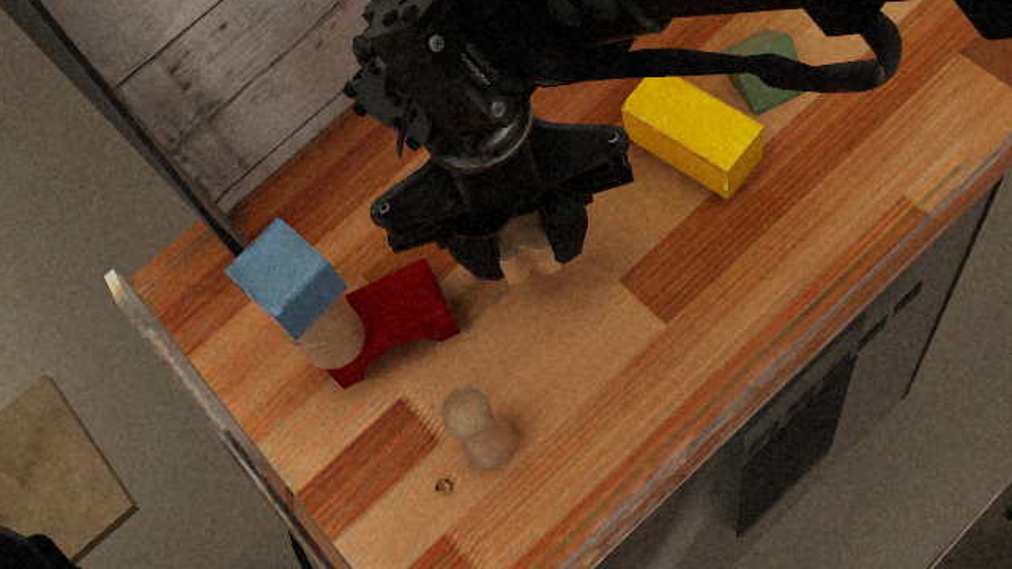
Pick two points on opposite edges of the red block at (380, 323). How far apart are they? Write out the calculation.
Real size ≈ 3.1 cm
Edges: (363, 287), (392, 348)
Size in pixels = √((392 - 363)² + (348 - 287)²) = 68 px
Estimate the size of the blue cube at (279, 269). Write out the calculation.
Real size ≈ 3.9 cm
Edges: (252, 242), (322, 313)
Size in pixels = √((322 - 252)² + (313 - 242)²) = 100 px
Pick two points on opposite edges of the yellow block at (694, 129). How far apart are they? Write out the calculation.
Real size ≈ 6.5 cm
Edges: (632, 91), (753, 166)
Size in pixels = √((753 - 632)² + (166 - 91)²) = 142 px
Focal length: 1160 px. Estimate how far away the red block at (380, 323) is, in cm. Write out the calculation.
Distance = focal length × real size / size in pixels = 1160 × 3.1 / 68 = 52.9 cm
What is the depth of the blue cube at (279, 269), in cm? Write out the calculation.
Distance = focal length × real size / size in pixels = 1160 × 3.9 / 100 = 45.2 cm
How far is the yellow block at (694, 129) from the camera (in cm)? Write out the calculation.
Distance = focal length × real size / size in pixels = 1160 × 6.5 / 142 = 53.1 cm
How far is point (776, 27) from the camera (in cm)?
56.9
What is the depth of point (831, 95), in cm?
54.7
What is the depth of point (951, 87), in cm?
53.5
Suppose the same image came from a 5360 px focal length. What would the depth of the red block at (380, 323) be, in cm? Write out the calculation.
Distance = focal length × real size / size in pixels = 5360 × 3.1 / 68 = 244.4 cm
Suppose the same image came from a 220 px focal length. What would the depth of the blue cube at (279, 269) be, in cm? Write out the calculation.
Distance = focal length × real size / size in pixels = 220 × 3.9 / 100 = 8.6 cm
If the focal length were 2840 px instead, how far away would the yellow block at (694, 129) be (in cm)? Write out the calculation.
Distance = focal length × real size / size in pixels = 2840 × 6.5 / 142 = 130.0 cm
